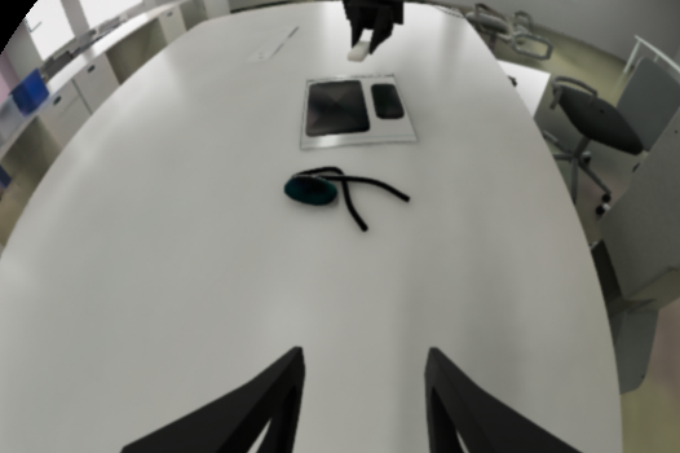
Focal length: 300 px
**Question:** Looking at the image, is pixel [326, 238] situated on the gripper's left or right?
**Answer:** left

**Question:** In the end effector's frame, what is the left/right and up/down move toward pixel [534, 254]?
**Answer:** right 18.9 centimetres / down 5.0 centimetres

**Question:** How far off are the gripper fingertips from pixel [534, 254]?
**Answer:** 29.2 centimetres

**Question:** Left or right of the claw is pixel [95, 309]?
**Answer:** left

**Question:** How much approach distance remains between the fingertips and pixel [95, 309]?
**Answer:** 13.1 centimetres

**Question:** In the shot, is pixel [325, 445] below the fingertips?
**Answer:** yes

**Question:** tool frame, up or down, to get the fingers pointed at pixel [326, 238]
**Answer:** down

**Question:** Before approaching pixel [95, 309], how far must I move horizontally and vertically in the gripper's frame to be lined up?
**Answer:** left 36.9 centimetres / down 8.7 centimetres

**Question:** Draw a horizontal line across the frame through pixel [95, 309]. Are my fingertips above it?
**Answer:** no

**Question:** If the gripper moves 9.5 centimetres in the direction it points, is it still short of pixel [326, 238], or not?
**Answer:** yes

